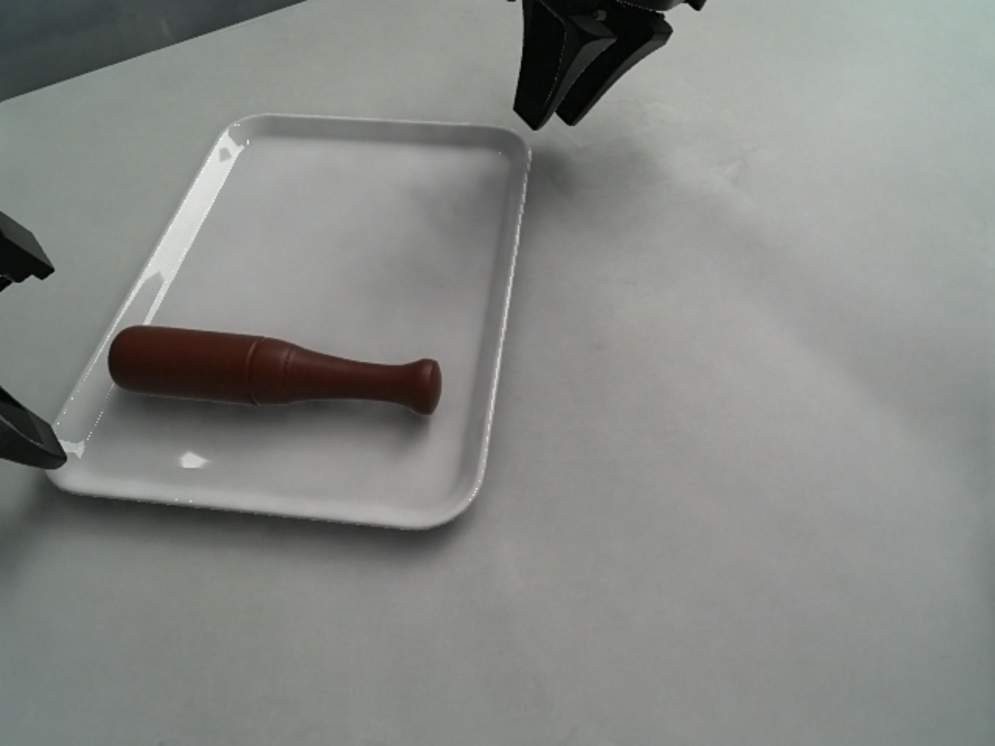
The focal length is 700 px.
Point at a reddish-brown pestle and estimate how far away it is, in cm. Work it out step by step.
Pixel: (275, 364)
Edges: (107, 356), (441, 388)
Apparent size = sqrt((441 - 107)^2 + (388 - 356)^2) = 336 px
Physical size ≈ 14.4 cm
Distance from the camera = focal length * physical size / apparent size = 700 * 14.4 / 336 = 30.0 cm
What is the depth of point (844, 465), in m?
0.297
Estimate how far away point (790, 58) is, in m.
0.478
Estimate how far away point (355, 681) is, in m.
0.252
